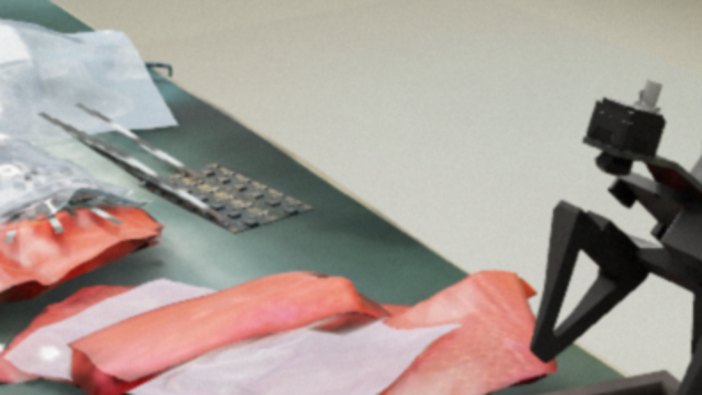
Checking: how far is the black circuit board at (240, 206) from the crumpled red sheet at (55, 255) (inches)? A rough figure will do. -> 7
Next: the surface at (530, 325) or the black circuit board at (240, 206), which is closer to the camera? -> surface at (530, 325)
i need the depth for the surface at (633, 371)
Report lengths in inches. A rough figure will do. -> 107
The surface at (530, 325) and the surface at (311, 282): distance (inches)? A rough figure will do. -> 5
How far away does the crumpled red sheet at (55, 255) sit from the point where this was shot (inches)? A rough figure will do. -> 47
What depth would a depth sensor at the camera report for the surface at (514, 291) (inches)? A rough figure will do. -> 42
